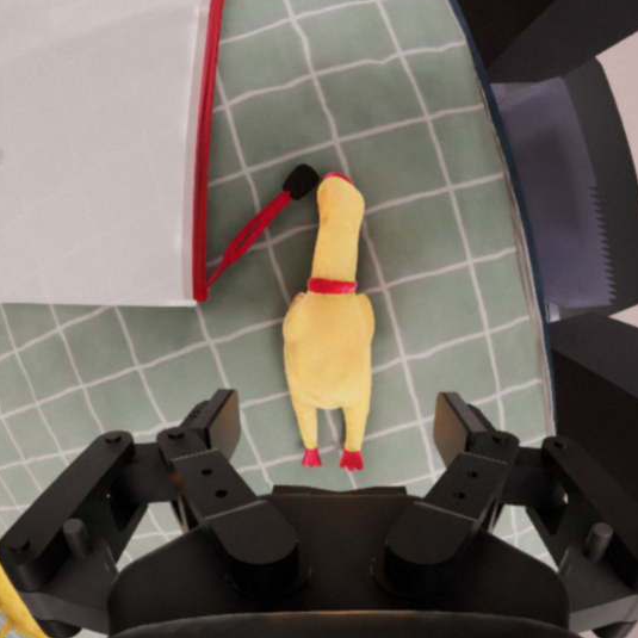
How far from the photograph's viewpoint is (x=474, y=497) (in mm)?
68

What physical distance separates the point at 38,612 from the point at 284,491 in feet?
0.207

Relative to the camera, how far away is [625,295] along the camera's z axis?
2.381 feet

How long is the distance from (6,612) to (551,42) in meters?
0.909

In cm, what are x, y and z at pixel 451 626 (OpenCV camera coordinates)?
(1.0, 2.4, 2.3)

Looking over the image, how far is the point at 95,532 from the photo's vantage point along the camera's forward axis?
7.3 centimetres

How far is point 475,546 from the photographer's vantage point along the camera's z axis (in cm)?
6.1

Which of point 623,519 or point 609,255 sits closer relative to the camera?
point 623,519

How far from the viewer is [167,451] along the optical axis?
0.314 ft

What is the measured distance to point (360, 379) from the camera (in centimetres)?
18.6

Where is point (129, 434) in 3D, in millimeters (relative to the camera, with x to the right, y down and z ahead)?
(-56, 33, 103)

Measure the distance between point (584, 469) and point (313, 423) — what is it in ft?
0.463

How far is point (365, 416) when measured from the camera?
0.199 meters

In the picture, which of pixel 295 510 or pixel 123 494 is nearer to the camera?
pixel 295 510

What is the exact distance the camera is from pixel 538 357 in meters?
0.197

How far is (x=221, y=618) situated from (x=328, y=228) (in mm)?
162
